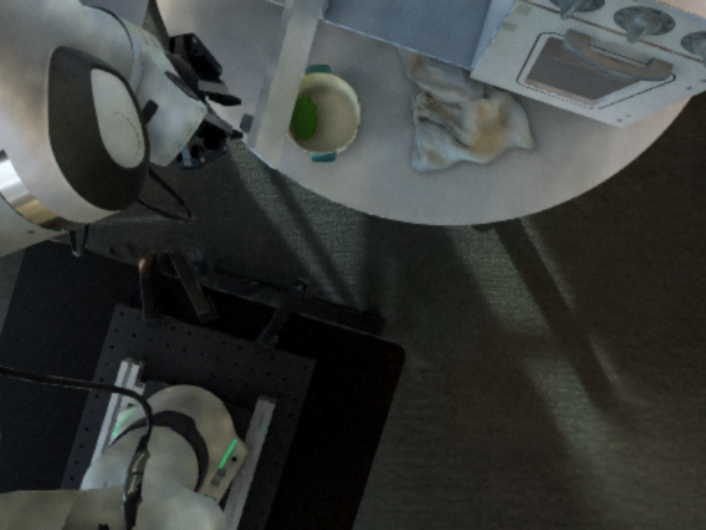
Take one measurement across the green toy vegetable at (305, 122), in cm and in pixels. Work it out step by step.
True size ~ 7.2 cm
Endpoints: (305, 94), (305, 139)
Size in the image = 139 - 94 = 45 px
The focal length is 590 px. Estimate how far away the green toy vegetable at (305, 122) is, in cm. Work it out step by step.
Depth = focal length * true size / size in the image = 590 * 7.2 / 45 = 94.4 cm
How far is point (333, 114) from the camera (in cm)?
97.7
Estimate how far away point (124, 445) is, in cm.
64.5
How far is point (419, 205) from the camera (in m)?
0.994
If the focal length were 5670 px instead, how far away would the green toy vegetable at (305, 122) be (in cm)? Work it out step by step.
Depth = focal length * true size / size in the image = 5670 * 7.2 / 45 = 907.2 cm
